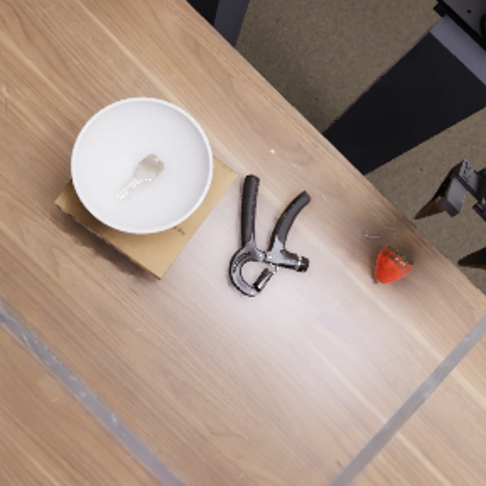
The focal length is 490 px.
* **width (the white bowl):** 14.4 cm.
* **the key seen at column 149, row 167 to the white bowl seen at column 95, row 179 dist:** 6.1 cm.
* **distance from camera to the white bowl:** 52.7 cm.
